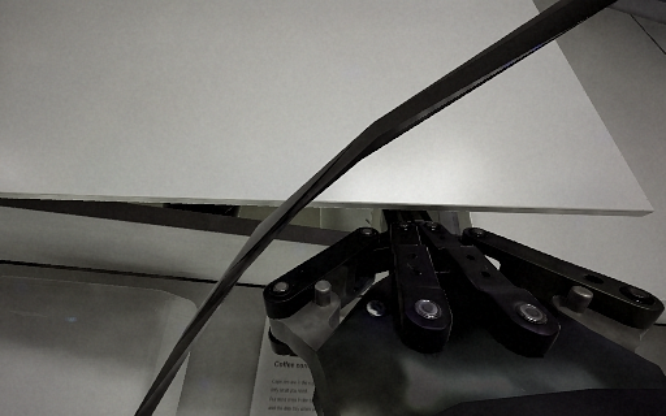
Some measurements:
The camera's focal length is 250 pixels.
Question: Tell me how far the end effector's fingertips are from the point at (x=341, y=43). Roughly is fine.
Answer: 13 centimeters

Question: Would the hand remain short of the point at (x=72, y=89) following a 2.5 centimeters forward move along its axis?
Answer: Yes

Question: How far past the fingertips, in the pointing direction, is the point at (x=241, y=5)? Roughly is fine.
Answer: 12 centimeters

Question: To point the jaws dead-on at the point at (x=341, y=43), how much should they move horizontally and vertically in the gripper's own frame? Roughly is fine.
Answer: 4 centimeters to the left, 10 centimeters up

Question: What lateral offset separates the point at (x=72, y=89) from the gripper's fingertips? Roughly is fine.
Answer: 23 centimeters to the left

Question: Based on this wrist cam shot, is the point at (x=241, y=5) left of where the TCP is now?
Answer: Yes

